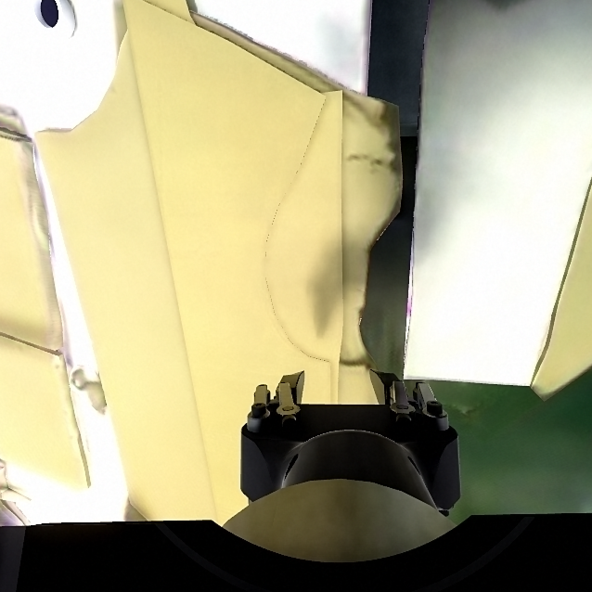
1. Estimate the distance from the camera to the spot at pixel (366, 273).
Around 0.226 meters
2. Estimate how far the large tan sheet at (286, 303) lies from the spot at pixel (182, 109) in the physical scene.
Around 0.190 meters
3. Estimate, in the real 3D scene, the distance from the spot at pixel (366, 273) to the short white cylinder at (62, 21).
Around 0.333 meters
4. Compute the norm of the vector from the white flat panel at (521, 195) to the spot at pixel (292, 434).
Around 0.316 meters
